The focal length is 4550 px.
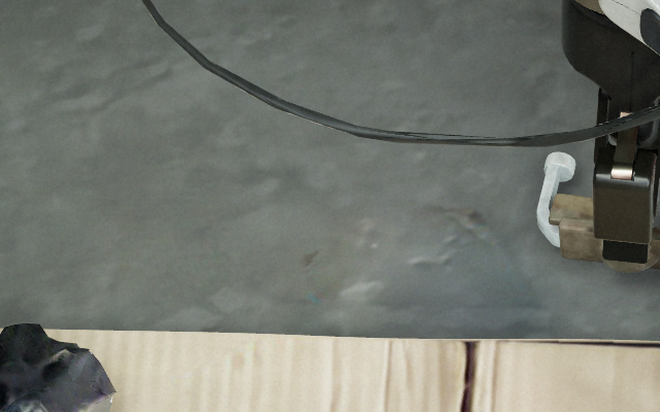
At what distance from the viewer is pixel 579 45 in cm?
209.2

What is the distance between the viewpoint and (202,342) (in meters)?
2.21

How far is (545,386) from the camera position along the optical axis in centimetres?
218.1

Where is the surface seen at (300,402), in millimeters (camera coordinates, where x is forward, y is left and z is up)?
(2181, 14, -94)

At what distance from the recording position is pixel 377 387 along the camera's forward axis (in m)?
2.18

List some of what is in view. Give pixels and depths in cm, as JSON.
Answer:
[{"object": "motor bracket", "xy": [557, 213], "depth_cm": 222.8}, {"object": "cloth rag", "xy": [21, 388], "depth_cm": 214.4}]

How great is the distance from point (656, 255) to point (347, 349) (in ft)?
0.52

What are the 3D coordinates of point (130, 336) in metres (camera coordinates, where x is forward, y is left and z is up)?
(2.211, 0.097, -0.063)

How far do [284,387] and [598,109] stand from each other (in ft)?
0.68

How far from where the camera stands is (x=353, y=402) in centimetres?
217.9

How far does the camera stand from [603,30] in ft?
6.79

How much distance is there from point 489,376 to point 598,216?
0.11m

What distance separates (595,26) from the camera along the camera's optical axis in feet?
6.79

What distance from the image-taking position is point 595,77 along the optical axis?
2098 millimetres
